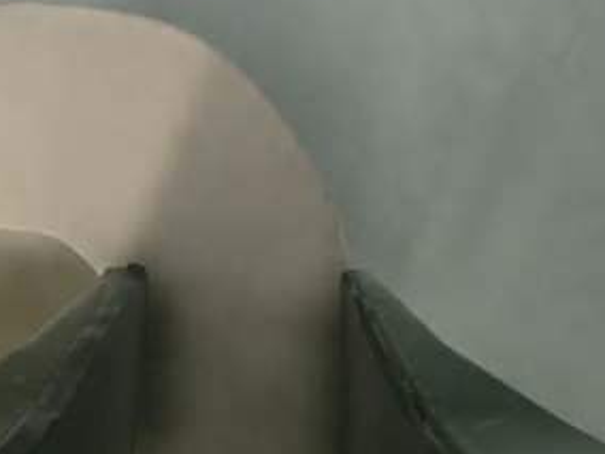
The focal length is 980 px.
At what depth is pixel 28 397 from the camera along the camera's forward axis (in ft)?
0.307

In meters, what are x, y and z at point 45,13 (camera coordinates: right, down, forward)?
(-0.041, -0.034, 0.156)

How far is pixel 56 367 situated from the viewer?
0.335ft

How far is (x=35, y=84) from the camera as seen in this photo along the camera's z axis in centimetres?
15.4

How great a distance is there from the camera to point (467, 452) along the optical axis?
0.082 metres

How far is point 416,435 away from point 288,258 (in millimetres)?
60

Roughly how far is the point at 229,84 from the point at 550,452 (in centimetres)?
8.7

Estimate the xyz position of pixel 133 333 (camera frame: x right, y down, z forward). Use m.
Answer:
(-0.023, 0.015, 0.134)

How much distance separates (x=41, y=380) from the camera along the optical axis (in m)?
0.098

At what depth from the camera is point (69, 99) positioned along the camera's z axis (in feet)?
0.504

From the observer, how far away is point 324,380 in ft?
0.480

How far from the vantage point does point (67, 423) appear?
0.092 m

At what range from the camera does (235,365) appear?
147mm

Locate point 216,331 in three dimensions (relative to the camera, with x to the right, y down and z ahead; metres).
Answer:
(-0.013, 0.016, 0.148)
